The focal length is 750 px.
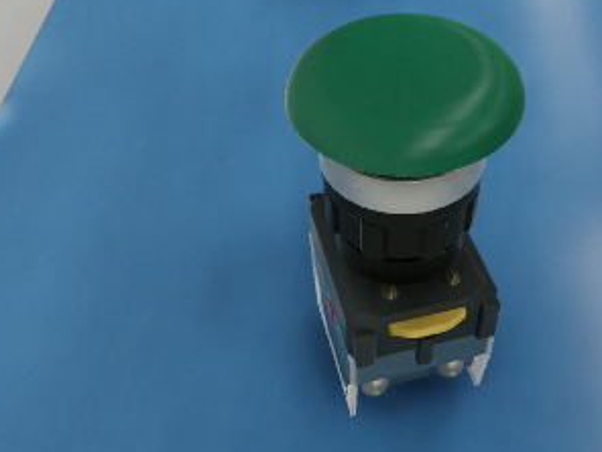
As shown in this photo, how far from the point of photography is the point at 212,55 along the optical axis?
264 millimetres

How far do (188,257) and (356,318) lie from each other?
0.246 ft

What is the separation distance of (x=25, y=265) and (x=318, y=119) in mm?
120

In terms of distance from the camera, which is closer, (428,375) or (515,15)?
(428,375)

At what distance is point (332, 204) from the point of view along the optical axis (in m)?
0.13

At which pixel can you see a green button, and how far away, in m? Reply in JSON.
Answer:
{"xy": [399, 192], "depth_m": 0.120}

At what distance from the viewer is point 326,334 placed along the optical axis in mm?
181

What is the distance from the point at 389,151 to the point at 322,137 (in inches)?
0.43

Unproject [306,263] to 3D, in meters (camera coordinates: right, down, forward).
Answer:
(0.001, 0.010, 0.196)

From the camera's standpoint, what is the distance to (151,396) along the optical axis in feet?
0.57

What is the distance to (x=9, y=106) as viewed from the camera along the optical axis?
0.25 metres

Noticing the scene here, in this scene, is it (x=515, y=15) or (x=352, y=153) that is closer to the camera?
(x=352, y=153)

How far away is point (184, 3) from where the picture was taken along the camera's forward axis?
289 millimetres

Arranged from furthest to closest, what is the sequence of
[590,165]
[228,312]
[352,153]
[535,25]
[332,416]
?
[535,25]
[590,165]
[228,312]
[332,416]
[352,153]

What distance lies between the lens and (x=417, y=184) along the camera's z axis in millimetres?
119

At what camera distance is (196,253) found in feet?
0.66

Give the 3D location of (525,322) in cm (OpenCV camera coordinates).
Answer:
(5.5, 2.3, 17.9)
